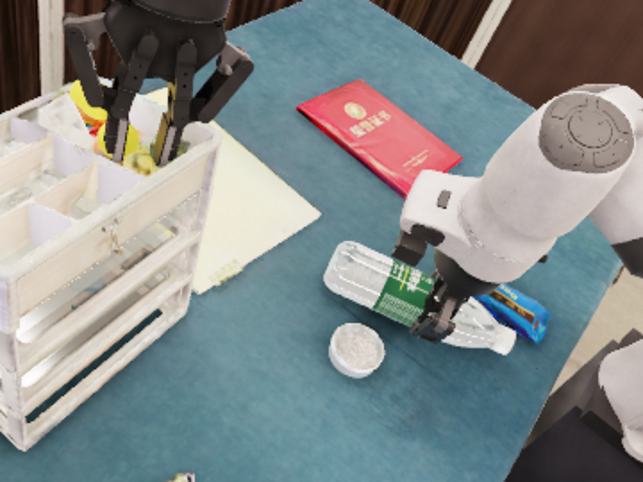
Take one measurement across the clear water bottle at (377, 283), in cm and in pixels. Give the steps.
Real span ≈ 6.0 cm
Edge pixels: (367, 306), (389, 258)
Span in the image = sqrt((389 - 367)^2 + (306 - 258)^2) = 53 px
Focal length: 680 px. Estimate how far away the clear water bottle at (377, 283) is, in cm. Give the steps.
Distance = focal length * real span / span in the image = 680 * 6.0 / 53 = 77.0 cm
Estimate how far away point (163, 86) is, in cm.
94.9
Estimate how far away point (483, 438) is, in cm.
72.3
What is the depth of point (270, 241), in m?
0.811
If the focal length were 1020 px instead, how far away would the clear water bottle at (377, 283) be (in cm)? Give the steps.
Distance = focal length * real span / span in the image = 1020 * 6.0 / 53 = 115.5 cm
